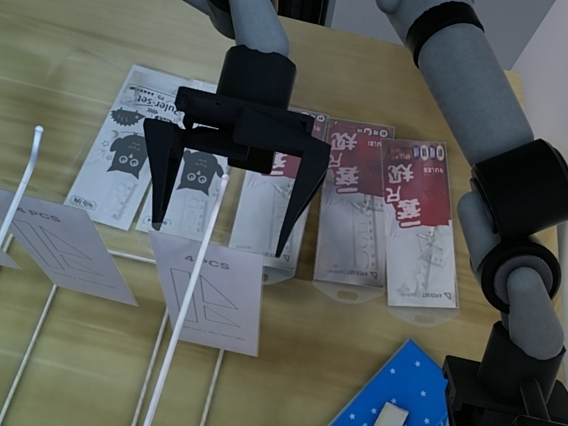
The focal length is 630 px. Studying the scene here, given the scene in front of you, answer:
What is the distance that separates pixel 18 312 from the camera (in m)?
0.669

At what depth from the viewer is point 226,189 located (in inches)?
29.23

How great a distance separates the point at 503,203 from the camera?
0.433m

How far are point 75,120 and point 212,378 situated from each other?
34.8 centimetres

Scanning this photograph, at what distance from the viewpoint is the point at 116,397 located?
2.102 feet

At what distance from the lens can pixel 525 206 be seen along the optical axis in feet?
1.416

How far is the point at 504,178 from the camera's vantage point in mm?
436

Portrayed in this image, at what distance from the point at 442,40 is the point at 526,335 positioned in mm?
239

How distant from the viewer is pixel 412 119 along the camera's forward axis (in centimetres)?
80.0

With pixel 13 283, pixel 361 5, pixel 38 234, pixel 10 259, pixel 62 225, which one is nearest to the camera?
pixel 62 225

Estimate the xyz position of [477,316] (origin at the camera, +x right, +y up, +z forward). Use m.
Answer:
(0.216, -0.115, 0.699)

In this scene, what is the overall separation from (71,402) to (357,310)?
0.304 meters

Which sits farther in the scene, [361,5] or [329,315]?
[361,5]

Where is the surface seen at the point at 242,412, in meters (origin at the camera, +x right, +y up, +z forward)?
(-0.042, -0.201, 0.642)

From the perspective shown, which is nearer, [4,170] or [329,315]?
[329,315]

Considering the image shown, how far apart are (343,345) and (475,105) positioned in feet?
1.025

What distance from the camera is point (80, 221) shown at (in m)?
0.443
